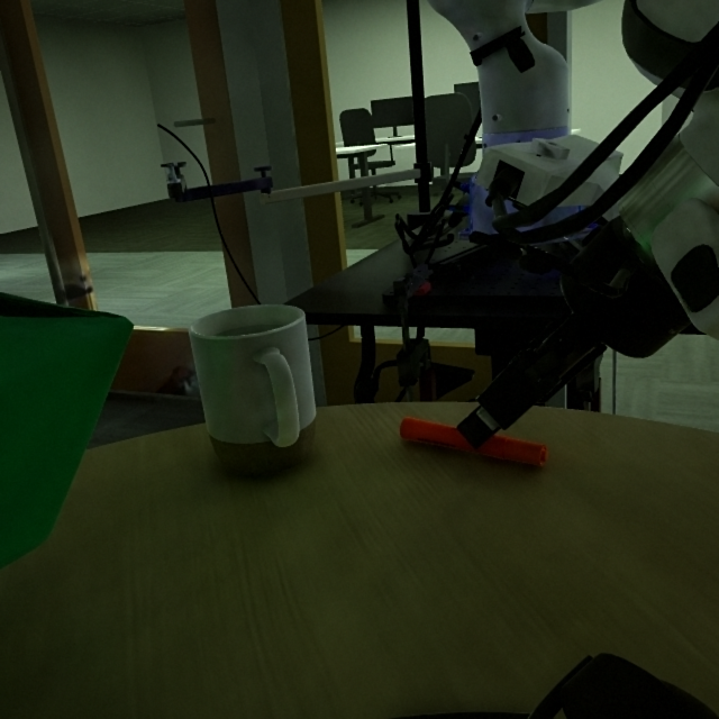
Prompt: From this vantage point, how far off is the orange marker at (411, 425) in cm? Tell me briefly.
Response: Depth: 55.2 cm.

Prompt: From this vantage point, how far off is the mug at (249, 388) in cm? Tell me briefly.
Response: Depth: 49.7 cm.

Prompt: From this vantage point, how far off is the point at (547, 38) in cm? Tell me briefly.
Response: Depth: 179.6 cm.

